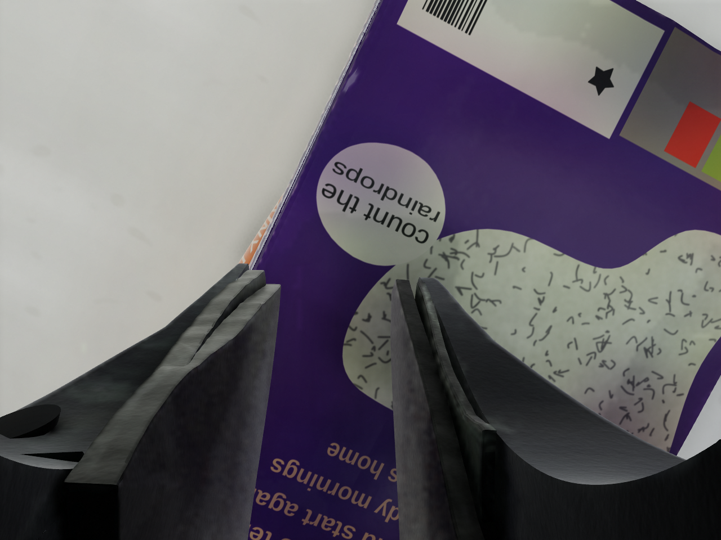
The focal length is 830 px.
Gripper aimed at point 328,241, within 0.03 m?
No.
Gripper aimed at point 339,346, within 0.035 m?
No.
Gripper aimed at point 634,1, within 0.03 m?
No.
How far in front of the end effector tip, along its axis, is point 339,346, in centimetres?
2.1 cm.
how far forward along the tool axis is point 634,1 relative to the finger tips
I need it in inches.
3.6 in.
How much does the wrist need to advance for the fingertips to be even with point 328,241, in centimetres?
4.1 cm.
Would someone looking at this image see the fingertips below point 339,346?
No.
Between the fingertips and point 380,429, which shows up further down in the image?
Point 380,429.
